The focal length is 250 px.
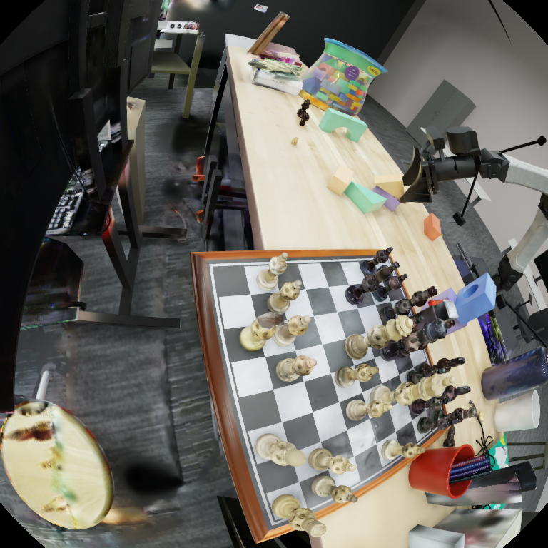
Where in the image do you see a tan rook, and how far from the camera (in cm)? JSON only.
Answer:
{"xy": [282, 504], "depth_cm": 17.8}

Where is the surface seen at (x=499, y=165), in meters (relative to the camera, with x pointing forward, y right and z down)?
(0.338, 0.492, -0.238)

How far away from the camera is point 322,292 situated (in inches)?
13.56

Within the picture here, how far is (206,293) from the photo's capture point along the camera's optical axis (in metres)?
0.28

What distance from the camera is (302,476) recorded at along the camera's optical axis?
211 mm

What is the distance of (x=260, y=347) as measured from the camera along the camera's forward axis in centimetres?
26.6

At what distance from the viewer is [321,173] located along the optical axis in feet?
1.77

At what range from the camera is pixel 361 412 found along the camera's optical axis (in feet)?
0.83

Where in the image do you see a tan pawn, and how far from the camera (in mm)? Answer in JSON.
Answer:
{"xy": [344, 378], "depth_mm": 276}

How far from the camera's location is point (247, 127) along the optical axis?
0.55m

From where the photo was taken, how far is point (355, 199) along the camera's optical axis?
51.6 centimetres

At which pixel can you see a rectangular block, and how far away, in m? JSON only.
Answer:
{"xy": [392, 180], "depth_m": 0.516}

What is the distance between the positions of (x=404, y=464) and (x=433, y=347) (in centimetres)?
23.7

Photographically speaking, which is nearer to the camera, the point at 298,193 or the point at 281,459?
the point at 281,459

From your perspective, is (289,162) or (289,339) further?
(289,162)

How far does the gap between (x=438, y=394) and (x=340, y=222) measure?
356mm

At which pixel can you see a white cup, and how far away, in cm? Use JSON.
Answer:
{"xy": [509, 412], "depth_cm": 33.0}

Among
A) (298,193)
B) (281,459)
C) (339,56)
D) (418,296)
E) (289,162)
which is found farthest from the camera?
(339,56)

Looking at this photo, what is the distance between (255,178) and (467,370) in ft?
2.05

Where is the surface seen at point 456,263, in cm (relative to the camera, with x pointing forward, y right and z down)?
(85.3, 78.1, -4.4)

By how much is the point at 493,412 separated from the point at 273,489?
1.981ft
